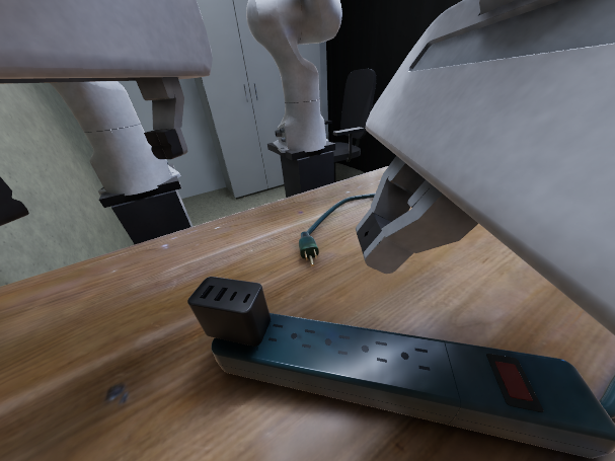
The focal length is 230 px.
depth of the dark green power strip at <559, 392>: 0.142 m.
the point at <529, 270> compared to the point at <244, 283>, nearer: The point at <244, 283>.
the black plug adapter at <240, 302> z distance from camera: 0.166 m.
